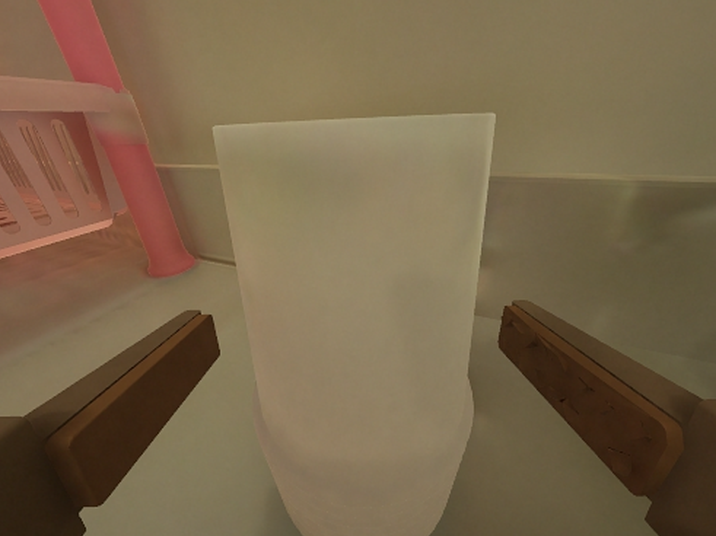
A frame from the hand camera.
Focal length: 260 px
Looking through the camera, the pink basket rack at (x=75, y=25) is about 6 in away.
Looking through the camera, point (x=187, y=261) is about 10 in away.
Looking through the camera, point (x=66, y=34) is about 6 in away.
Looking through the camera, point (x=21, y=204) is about 6 in away.
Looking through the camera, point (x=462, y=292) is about 2 in away.
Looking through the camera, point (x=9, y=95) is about 5 in away.
